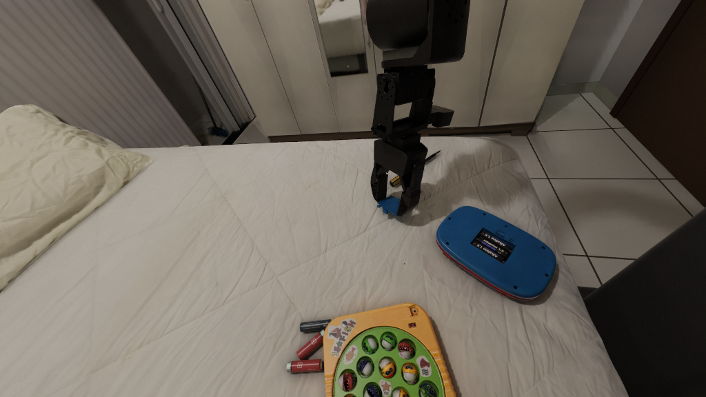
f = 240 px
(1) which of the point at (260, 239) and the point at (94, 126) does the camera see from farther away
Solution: I think the point at (94, 126).
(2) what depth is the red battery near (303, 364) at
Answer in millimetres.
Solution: 345 mm from the camera.
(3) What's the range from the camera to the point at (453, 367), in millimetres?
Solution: About 327 mm.
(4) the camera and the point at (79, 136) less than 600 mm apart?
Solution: no
